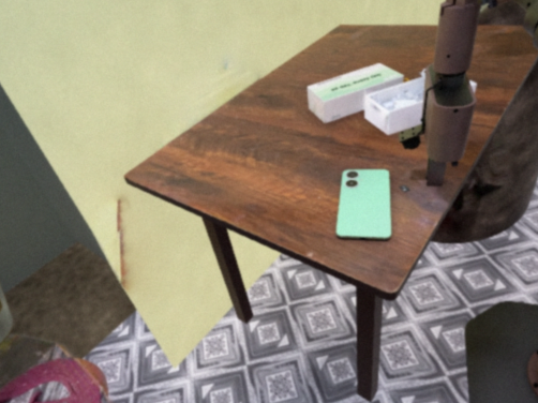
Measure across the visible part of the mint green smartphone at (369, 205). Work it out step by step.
Physical size ≈ 7.7 cm
Endpoints: (338, 205), (389, 205)
Size in the image = 389 − 338 = 51 px
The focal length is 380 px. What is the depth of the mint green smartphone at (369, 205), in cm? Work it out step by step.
Distance from the camera = focal length × physical size ÷ size in the image = 380 × 7.7 ÷ 51 = 57.4 cm
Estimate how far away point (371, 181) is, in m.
0.64
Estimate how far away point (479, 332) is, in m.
1.09
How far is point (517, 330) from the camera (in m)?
1.07
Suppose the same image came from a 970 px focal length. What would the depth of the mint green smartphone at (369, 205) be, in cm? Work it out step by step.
Distance from the camera = focal length × physical size ÷ size in the image = 970 × 7.7 ÷ 51 = 146.5 cm
